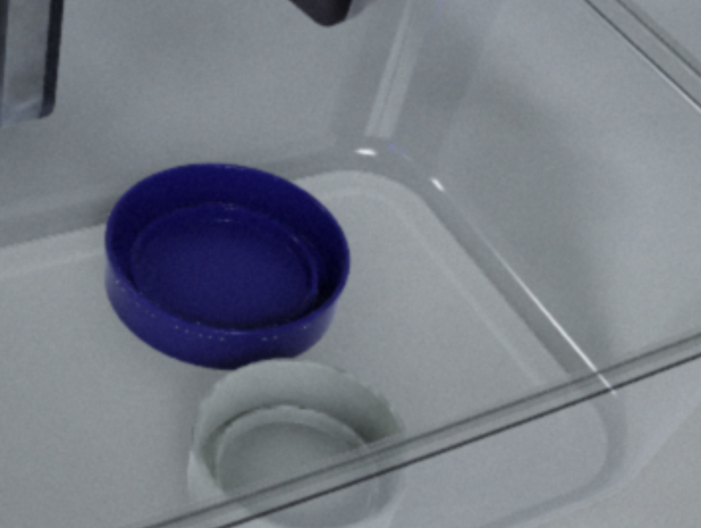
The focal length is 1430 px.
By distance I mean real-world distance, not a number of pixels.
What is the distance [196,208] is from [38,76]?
11.2 cm

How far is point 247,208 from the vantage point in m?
0.255

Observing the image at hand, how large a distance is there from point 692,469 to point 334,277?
0.223ft

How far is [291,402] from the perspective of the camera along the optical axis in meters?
0.227

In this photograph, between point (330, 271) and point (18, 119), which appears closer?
point (18, 119)

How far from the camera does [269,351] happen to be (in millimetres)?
231

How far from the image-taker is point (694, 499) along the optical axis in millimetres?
235

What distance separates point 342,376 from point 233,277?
0.112ft

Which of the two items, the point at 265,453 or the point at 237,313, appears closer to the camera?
the point at 265,453

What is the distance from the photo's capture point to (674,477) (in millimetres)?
238

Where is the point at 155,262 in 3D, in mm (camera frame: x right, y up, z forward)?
(-34, 0, 245)

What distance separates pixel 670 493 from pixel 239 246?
0.276ft

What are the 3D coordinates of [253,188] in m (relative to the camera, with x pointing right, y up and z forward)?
(-0.017, 0.014, 0.257)

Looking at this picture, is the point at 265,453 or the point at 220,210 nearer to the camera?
the point at 265,453

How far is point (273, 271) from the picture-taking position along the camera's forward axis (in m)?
0.249

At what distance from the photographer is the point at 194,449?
0.673 ft

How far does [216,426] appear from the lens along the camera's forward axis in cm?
22.1
